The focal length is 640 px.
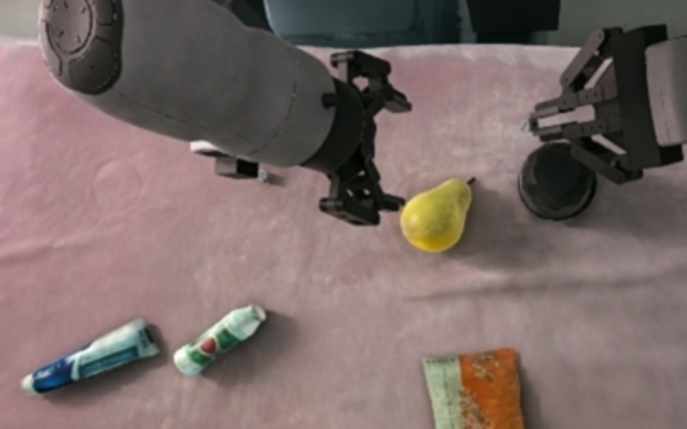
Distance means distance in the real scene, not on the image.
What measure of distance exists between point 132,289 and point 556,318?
0.52m

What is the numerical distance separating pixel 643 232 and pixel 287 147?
0.42 metres

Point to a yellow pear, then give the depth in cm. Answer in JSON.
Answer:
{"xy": [439, 225], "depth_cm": 66.9}

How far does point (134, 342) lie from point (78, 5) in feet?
1.77

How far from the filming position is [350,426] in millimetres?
723

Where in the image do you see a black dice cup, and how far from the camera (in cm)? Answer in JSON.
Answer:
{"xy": [544, 168], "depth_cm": 64.0}

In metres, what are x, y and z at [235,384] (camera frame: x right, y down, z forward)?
(-0.131, 0.206, 0.774)

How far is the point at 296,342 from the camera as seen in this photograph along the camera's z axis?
2.490ft

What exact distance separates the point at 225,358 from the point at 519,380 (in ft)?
1.15

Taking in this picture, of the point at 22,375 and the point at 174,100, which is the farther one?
the point at 22,375

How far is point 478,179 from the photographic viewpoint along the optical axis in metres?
0.73

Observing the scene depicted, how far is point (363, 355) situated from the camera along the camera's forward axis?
2.401ft

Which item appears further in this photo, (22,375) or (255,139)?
(22,375)

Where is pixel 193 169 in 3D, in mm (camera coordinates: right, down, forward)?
(-191, -56, 836)

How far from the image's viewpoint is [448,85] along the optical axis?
29.65 inches

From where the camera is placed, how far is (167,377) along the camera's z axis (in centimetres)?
79.9

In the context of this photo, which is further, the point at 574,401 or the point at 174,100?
the point at 574,401

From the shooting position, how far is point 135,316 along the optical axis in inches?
32.51

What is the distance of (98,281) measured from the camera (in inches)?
33.44
